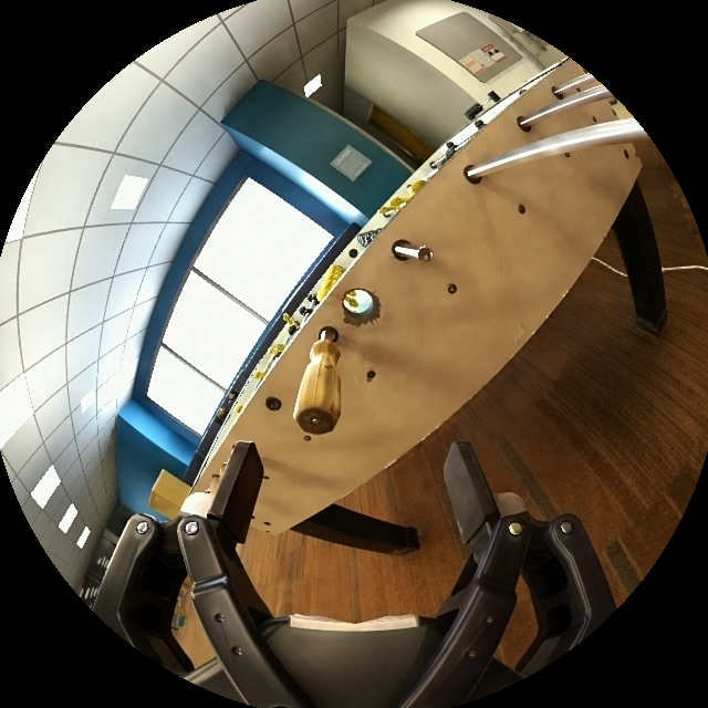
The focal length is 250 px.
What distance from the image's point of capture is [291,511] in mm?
547

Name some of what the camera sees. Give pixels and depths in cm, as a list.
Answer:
- foosball rod (318,391): 19.1 cm

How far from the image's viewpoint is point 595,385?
58.7cm

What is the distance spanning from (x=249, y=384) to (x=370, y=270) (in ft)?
2.586

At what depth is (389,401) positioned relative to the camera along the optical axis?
0.394 m

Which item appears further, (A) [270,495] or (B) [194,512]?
(A) [270,495]

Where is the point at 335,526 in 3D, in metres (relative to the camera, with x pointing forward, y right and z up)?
(0.666, -0.057, -0.540)

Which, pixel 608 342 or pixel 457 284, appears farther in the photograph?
pixel 608 342

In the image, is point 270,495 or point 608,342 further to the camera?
point 608,342

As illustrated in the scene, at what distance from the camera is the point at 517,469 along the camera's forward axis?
69.8 centimetres

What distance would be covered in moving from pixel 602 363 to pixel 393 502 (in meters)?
1.098

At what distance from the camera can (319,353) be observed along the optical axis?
265 millimetres

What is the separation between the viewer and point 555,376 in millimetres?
761

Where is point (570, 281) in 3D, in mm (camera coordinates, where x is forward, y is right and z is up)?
(310, 372, 125)

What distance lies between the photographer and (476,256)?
0.297m

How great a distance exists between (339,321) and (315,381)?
146 millimetres

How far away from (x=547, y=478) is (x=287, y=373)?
0.845m

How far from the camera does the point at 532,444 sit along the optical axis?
0.705 meters
